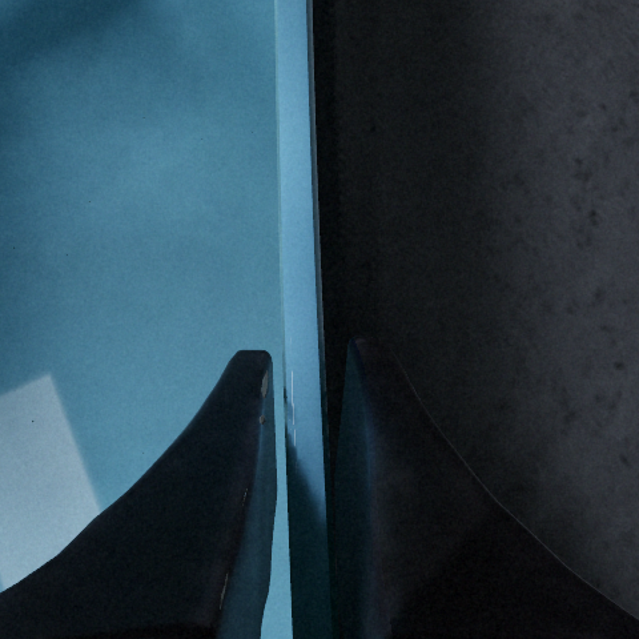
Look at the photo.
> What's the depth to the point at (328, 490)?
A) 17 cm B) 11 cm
B
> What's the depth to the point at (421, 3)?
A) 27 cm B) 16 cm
A
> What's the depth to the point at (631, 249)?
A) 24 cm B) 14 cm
A
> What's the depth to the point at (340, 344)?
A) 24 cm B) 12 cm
A
